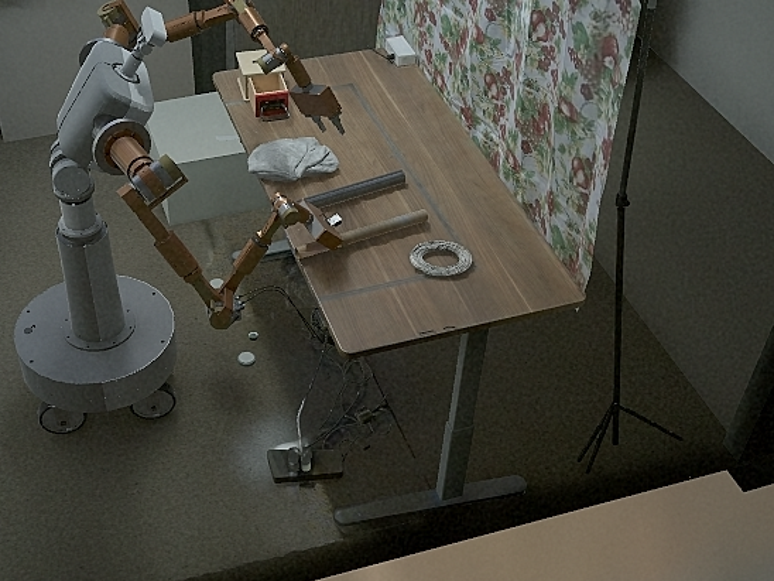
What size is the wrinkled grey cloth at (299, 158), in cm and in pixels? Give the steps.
Real size: about 28.1 cm
Edge pixels: (247, 163), (334, 156)
Size in pixels = sqrt((334 - 247)^2 + (163 - 156)^2) = 87 px
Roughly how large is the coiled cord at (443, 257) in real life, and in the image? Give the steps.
Real size: about 18.0 cm
Edge pixels: (409, 257), (471, 257)
Size in pixels = 471 - 409 = 62 px
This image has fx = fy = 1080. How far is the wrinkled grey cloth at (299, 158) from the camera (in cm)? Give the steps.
Depth = focal length * real size / size in pixels = 1080 * 28.1 / 87 = 348.8 cm
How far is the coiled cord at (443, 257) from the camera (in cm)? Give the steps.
Depth = focal length * real size / size in pixels = 1080 * 18.0 / 62 = 313.5 cm
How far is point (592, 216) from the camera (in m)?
2.904
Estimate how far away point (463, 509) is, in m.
3.618
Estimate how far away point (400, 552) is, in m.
3.492
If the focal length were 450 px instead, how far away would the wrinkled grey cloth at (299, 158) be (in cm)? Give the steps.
Depth = focal length * real size / size in pixels = 450 * 28.1 / 87 = 145.3 cm
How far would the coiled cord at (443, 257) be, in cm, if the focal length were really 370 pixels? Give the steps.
Depth = focal length * real size / size in pixels = 370 * 18.0 / 62 = 107.4 cm
